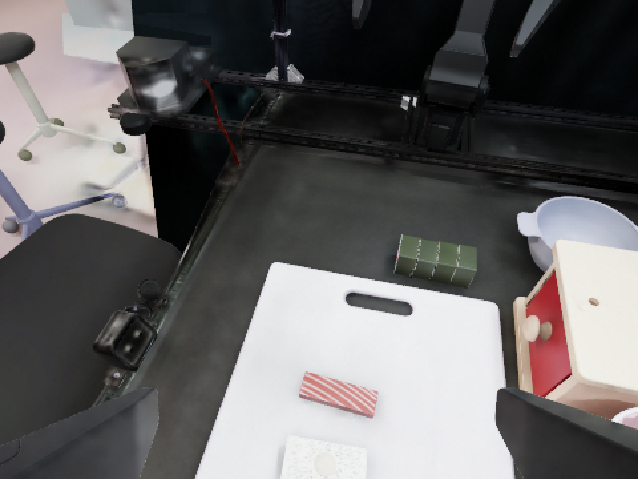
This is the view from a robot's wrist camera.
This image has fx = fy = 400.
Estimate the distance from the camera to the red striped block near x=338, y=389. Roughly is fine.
Approx. 40 centimeters
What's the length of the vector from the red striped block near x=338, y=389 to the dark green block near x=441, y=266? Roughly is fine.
Approx. 19 centimeters
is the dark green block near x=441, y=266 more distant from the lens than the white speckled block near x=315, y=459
Yes
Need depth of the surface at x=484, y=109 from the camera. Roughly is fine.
Approx. 77 centimeters
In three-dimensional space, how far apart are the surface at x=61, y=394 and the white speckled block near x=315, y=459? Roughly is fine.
Approx. 48 centimeters
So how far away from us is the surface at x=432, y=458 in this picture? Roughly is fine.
Approx. 37 centimeters
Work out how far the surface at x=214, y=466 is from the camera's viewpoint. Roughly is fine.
Approx. 36 centimeters
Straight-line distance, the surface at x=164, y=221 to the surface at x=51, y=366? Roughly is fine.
Approx. 65 centimeters
